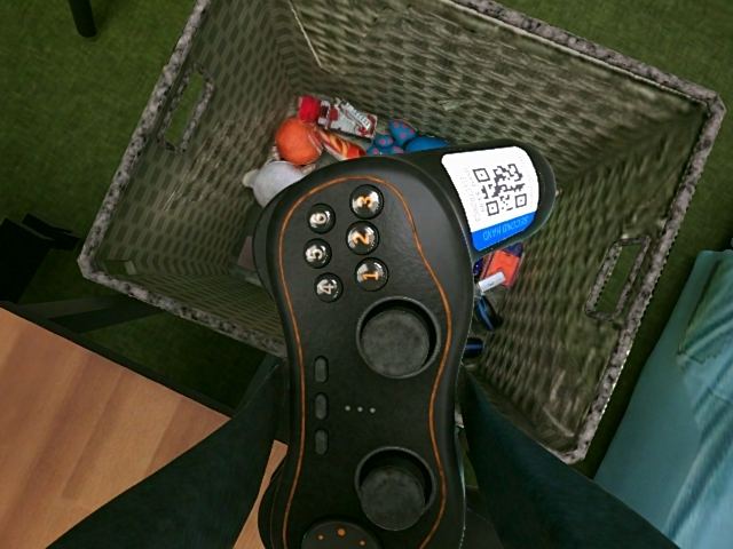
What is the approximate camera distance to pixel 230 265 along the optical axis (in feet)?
2.502

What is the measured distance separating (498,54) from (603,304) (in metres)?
0.480

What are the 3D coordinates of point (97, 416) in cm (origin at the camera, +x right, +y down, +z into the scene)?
(-17.9, 9.5, 30.3)

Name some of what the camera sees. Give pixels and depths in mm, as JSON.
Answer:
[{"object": "black gamepad", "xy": [392, 273], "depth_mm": 120}, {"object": "orange plush toy", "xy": [333, 148], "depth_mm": 682}, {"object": "orange ball", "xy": [299, 138], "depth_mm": 709}]

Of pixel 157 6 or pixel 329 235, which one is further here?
pixel 157 6

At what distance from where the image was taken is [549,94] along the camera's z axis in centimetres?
52.4

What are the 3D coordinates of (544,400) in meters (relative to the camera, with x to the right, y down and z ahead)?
(0.203, 0.144, 0.520)

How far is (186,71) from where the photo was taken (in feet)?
1.522

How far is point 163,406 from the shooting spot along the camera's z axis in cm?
30.4

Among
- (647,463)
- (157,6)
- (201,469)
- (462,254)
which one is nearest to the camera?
(201,469)

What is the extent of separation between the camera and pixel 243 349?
2.507 ft

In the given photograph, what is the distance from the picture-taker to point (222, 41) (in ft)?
1.645

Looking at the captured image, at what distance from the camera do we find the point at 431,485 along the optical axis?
12.6cm

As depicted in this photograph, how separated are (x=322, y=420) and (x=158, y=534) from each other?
2.39 inches

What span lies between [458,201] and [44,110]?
901 mm

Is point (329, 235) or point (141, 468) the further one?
point (141, 468)

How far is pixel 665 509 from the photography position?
1.660 feet

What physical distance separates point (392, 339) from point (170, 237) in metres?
0.516
